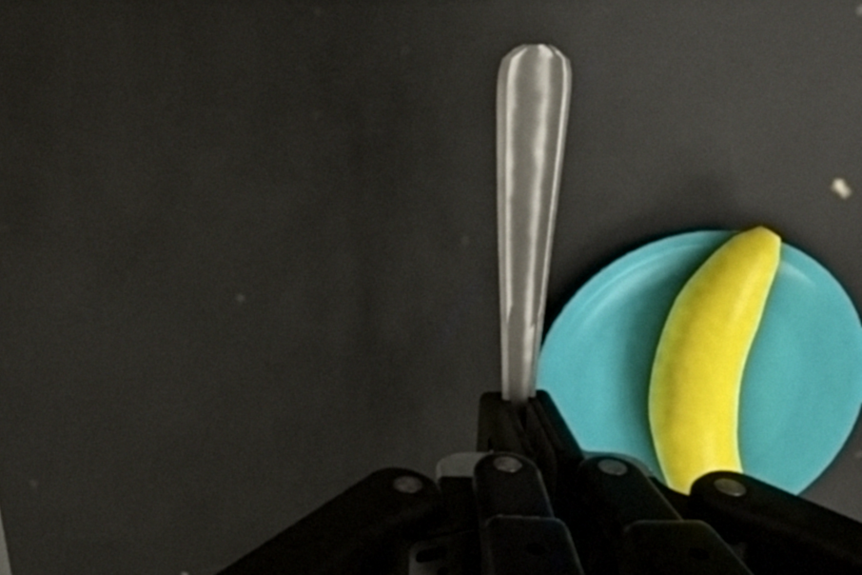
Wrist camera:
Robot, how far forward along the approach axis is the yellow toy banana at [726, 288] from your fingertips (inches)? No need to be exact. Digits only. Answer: 1
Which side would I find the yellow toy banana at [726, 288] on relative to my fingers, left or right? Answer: right
